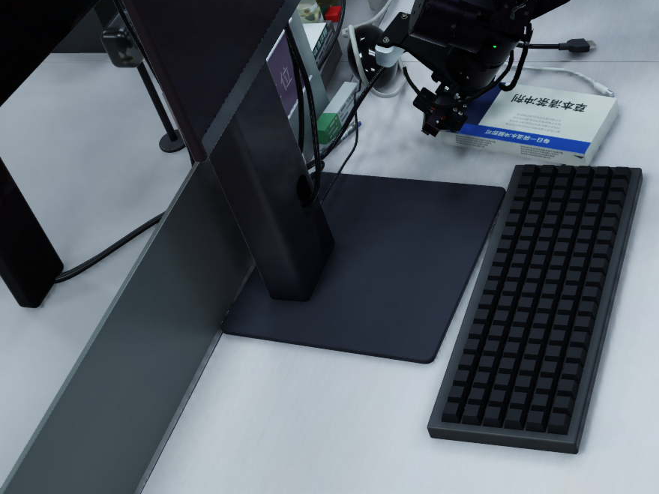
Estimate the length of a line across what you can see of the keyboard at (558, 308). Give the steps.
True span: about 14.4 cm
Endpoints: (473, 288), (609, 320)
Apparent span = sqrt((609 - 473)^2 + (320 - 288)^2) = 140 px
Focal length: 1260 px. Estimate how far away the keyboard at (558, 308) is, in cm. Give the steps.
Depth = focal length * true span / apparent span = 1260 * 14.4 / 140 = 129.6 cm
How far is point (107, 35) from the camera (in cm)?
147.1
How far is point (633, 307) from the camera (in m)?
1.227
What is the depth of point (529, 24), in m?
1.339
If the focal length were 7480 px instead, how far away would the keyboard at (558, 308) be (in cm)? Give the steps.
Depth = focal length * true span / apparent span = 7480 * 14.4 / 140 = 769.4 cm
